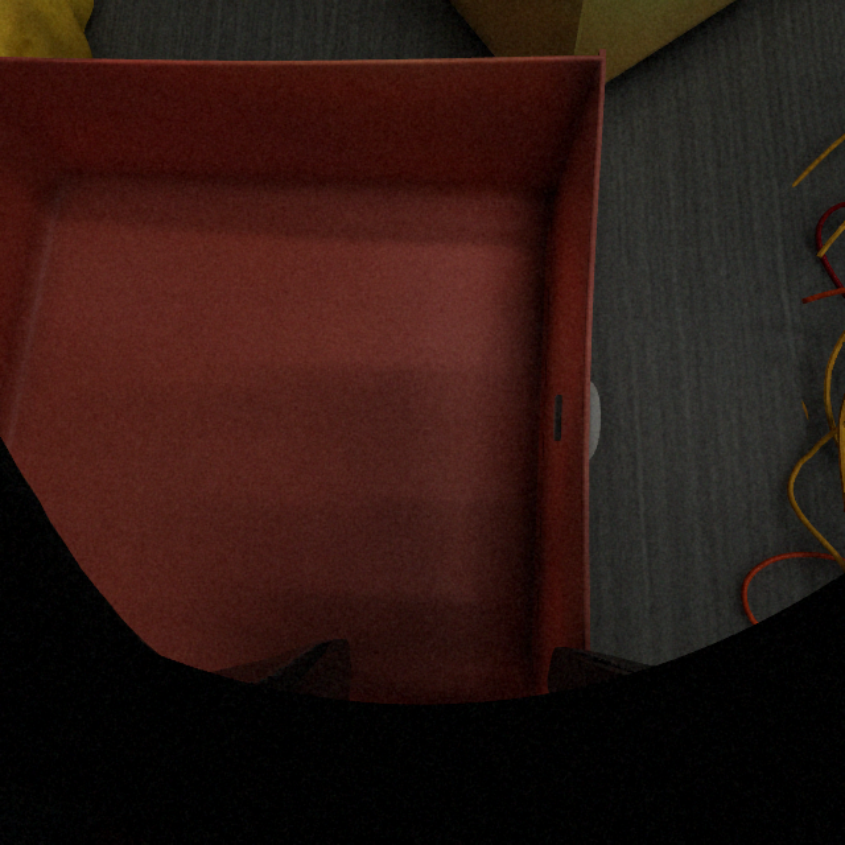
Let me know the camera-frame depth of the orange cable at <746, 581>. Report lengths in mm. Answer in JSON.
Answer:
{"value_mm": 178}
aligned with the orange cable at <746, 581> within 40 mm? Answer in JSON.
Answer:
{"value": false}
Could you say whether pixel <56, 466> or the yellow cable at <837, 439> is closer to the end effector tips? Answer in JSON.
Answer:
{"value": "yellow cable at <837, 439>"}
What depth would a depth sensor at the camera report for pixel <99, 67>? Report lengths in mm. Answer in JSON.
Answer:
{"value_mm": 159}
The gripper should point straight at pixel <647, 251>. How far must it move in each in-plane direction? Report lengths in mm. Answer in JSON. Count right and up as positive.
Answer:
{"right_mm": 77, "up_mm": 63}
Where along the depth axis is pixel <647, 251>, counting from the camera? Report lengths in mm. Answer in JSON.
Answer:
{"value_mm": 204}
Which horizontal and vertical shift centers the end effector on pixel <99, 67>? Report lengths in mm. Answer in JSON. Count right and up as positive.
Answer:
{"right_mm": -100, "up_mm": 118}
